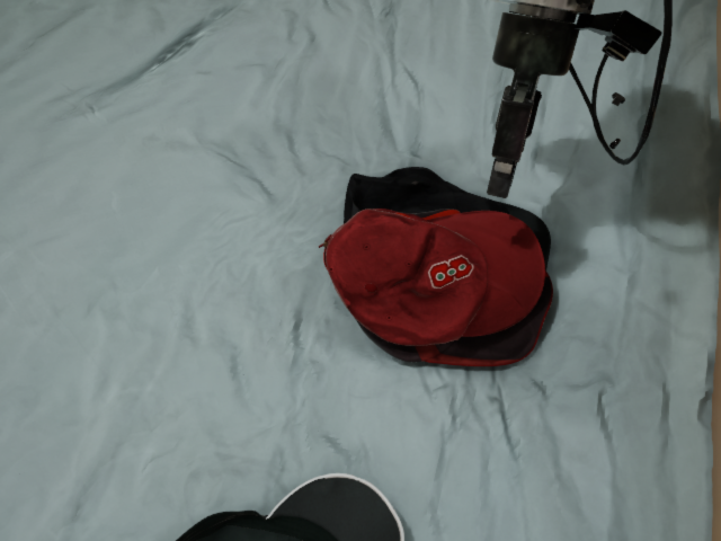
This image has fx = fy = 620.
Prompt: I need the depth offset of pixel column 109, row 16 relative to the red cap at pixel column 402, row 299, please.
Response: 536 millimeters

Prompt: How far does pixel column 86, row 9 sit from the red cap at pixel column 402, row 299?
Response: 1011 millimeters

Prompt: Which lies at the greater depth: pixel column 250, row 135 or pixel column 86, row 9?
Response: pixel column 86, row 9

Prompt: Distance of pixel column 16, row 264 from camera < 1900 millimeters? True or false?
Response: true

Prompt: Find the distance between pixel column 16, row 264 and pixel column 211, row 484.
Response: 506 millimeters

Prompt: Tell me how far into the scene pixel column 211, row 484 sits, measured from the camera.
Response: 736 millimeters

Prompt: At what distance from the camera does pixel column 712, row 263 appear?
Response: 729 millimeters

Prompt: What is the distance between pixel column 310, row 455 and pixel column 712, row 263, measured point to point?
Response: 528 millimeters

